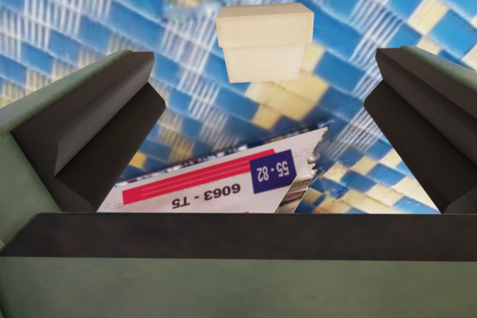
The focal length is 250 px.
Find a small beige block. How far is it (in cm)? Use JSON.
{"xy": [250, 56], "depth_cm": 15.2}
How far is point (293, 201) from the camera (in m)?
0.229
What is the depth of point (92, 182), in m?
0.056
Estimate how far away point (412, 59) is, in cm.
7.2
